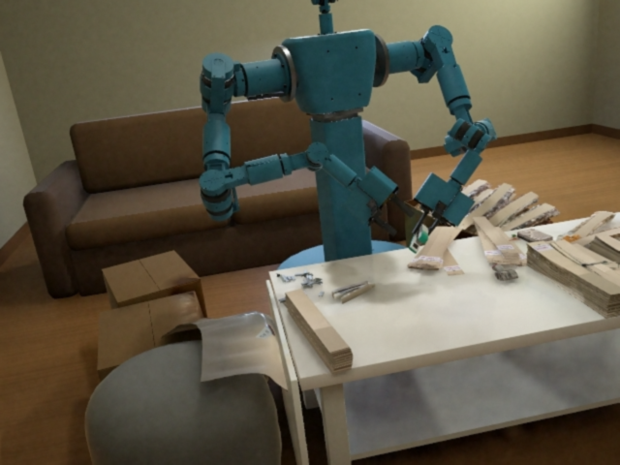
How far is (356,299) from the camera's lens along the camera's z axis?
154.0 centimetres

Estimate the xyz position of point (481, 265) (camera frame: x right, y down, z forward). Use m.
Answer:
(0.489, 0.095, 1.654)

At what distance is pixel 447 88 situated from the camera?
6.288 ft

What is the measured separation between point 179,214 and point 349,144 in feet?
3.83

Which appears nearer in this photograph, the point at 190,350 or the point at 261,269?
the point at 190,350

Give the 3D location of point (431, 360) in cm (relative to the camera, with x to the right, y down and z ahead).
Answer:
(26.5, 28.0, 126.8)

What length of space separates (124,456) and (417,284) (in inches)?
33.12

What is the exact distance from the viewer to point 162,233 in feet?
9.28

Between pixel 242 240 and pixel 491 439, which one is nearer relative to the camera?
pixel 491 439

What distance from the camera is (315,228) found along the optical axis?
117.10 inches

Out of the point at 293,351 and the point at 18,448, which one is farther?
the point at 18,448

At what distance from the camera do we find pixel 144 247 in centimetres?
285.1

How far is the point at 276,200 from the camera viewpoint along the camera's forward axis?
287.6 centimetres

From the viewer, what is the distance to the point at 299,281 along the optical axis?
5.546ft

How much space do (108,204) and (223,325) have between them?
1799 mm

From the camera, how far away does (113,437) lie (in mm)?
1248

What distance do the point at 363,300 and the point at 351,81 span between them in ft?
2.44
